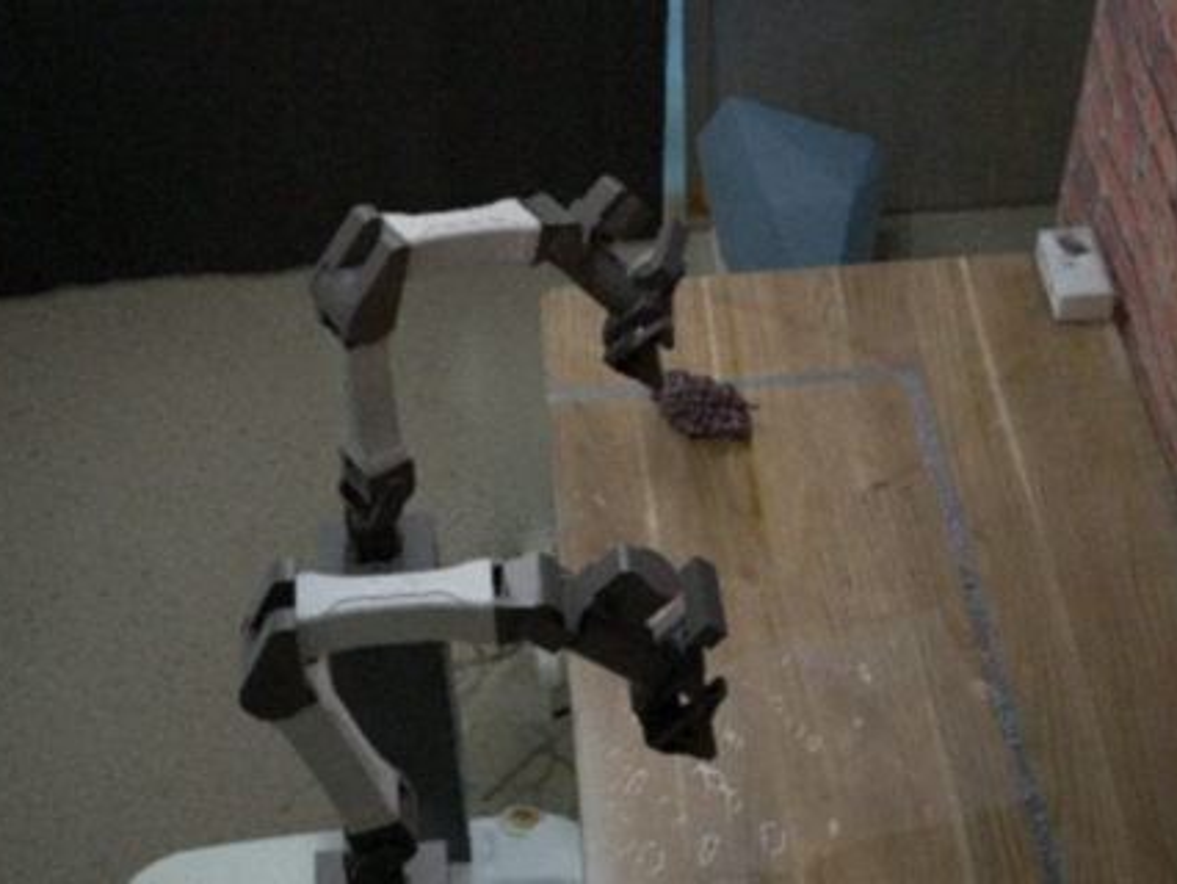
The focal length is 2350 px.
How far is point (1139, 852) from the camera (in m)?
2.422
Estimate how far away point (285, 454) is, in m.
4.204
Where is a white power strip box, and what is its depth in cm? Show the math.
Location: (1084, 296)
Endpoints: (1044, 282), (1104, 264)
Span in pixels = sqrt((1104 - 1044)^2 + (282 - 264)^2) = 63 px
Actual span: about 8.0 cm
Distance = focal length * actual span / span in pixels = 2350 * 8.0 / 63 = 298.4 cm
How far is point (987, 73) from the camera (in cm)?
437.0
